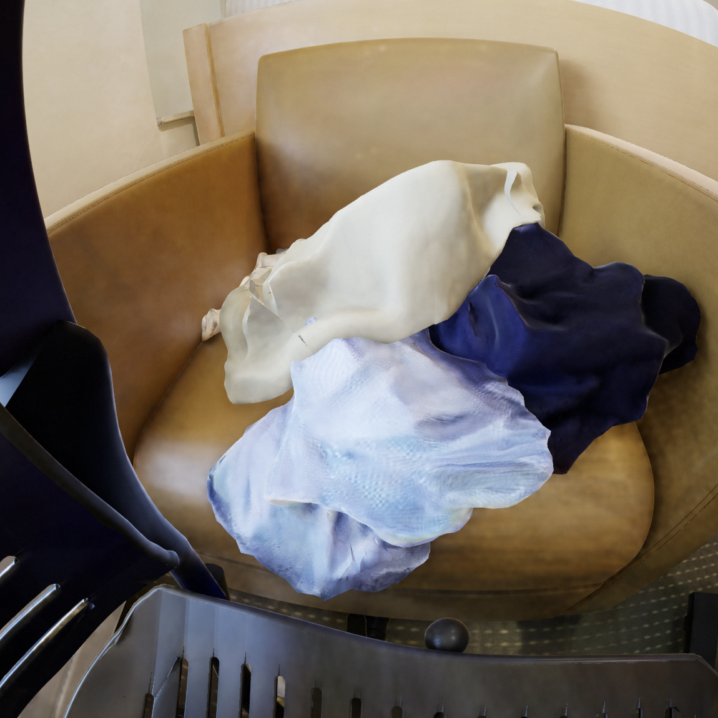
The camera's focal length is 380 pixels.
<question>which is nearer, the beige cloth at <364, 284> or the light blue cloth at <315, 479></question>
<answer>the light blue cloth</answer>
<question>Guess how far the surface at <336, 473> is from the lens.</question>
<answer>10.0 in</answer>
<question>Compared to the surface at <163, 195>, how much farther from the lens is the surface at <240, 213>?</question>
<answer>8.0 in</answer>
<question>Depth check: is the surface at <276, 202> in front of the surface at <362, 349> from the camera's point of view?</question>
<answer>no</answer>
